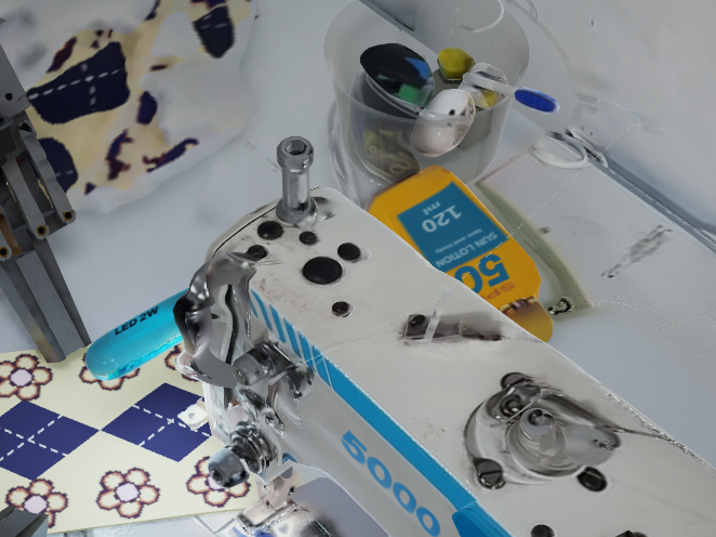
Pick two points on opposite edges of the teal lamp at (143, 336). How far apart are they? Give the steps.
Actual size ≈ 2.3 cm
Endpoints: (132, 318), (155, 357)
Apparent size = √((155 − 132)² + (357 − 318)²) = 45 px
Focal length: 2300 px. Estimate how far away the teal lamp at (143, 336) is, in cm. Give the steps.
Distance = focal length × actual size / apparent size = 2300 × 2.3 / 45 = 117.6 cm
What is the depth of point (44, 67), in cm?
142.0
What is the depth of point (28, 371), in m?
1.305
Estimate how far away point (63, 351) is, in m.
1.285
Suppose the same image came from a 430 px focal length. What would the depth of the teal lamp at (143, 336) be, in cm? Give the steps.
Distance = focal length × actual size / apparent size = 430 × 2.3 / 45 = 22.0 cm
